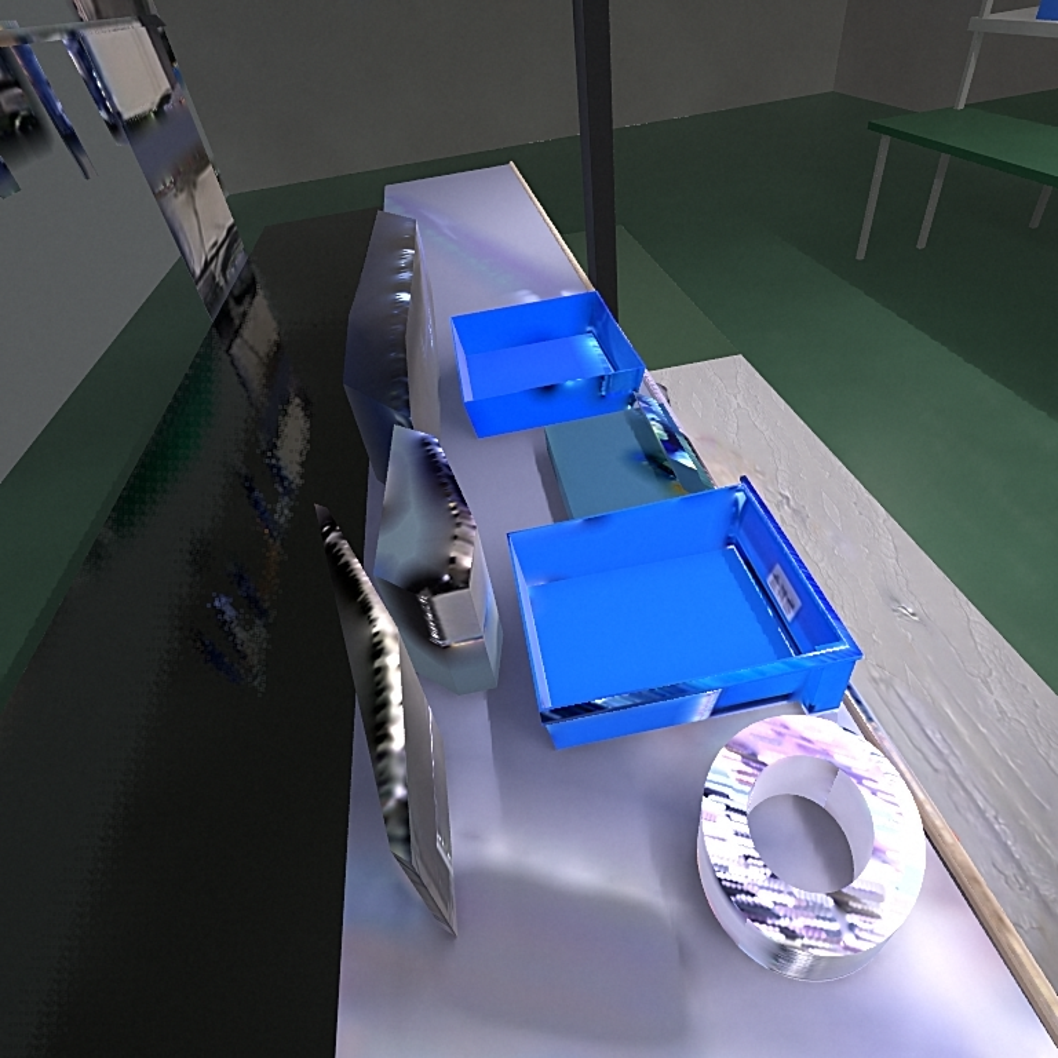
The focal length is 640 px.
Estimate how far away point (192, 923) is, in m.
0.848
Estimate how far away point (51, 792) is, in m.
1.020
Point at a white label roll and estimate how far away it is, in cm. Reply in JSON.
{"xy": [736, 885], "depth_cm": 39.0}
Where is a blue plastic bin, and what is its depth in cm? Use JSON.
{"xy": [743, 620], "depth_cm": 60.6}
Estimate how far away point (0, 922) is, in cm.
87.9
